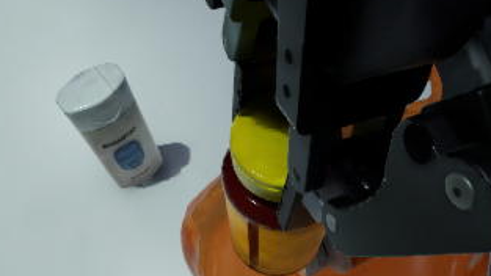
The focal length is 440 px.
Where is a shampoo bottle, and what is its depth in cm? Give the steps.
Location: (126, 154)
Edges: (100, 162), (150, 133)
Span in the image = √((150 - 100)² + (162 - 133)²) = 58 px
Physical span ≈ 4.4 cm
Distance from the camera = focal length · physical span / span in the image = 440 · 4.4 / 58 = 33.4 cm
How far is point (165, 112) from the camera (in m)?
0.413
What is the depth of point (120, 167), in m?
0.346
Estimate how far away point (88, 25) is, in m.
0.467
